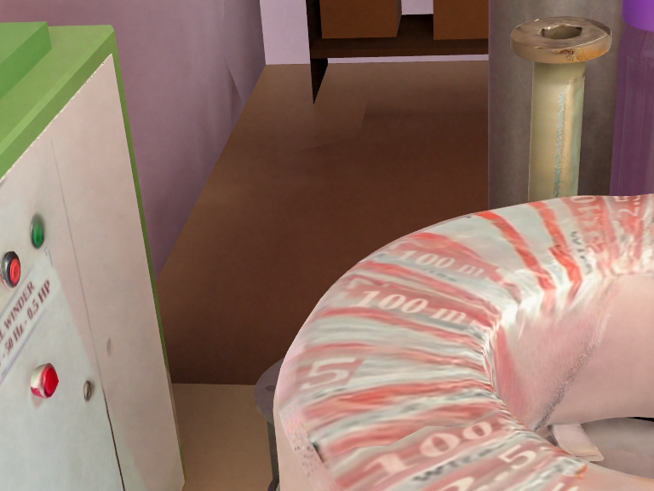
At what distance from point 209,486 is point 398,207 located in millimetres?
1010

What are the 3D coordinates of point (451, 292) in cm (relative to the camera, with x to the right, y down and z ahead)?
(5.7, 2.2, 51.4)

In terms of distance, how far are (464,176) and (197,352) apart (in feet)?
3.00

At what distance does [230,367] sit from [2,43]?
3.439 ft

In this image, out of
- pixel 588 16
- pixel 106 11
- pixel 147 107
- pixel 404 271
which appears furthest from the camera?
pixel 147 107

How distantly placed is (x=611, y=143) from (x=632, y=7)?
430 millimetres

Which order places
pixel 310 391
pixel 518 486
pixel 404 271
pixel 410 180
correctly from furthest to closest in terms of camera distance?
1. pixel 410 180
2. pixel 404 271
3. pixel 310 391
4. pixel 518 486

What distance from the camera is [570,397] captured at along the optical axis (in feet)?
1.79

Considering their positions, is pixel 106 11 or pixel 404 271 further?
pixel 106 11

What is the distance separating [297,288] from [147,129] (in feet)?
1.48

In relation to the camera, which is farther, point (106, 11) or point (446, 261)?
point (106, 11)

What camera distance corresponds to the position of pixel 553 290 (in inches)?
20.67

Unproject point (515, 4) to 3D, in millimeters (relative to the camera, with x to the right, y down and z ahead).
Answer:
(182, -232, 1084)

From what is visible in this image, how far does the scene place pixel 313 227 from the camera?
2560mm

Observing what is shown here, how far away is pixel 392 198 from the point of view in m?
2.66

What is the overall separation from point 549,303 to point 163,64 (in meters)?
2.01

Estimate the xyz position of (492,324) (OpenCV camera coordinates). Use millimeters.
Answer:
(73, 35, 497)

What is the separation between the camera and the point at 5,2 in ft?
5.38

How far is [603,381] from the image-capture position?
21.58 inches

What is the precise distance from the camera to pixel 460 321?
0.49m

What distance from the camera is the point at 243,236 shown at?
2543 millimetres

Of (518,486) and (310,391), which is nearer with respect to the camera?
(518,486)

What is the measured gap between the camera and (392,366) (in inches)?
18.24
